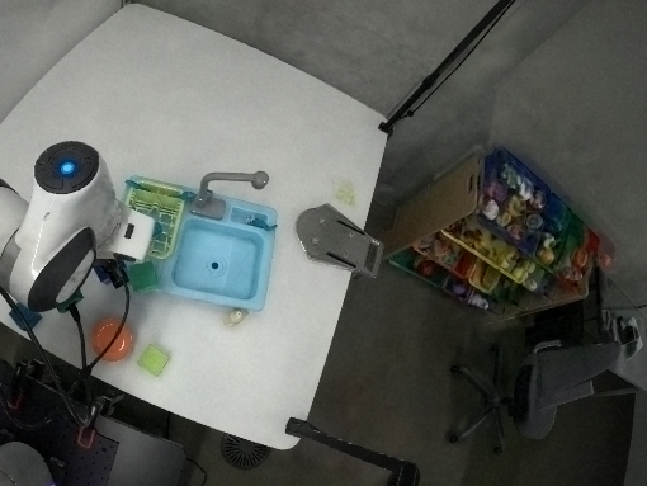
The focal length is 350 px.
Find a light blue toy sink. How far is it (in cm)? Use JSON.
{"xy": [215, 273], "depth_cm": 84.1}
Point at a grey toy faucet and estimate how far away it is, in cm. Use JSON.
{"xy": [215, 207], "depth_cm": 81.1}
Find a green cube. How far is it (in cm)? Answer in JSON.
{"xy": [140, 275], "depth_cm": 66.4}
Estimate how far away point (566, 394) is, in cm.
130.9
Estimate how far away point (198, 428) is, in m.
1.30
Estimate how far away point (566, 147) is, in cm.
116.9
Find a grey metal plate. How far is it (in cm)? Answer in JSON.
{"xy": [325, 231], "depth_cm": 100.7}
